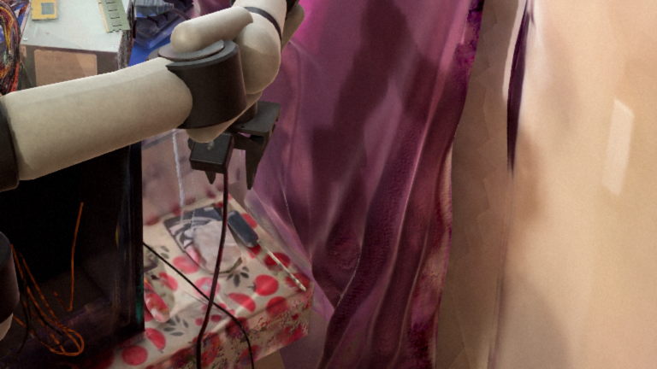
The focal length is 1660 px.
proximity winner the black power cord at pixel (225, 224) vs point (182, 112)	point (182, 112)
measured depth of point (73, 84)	1.49 m
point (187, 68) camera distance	1.51 m
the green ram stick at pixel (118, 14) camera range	1.89 m
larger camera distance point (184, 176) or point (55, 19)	point (184, 176)
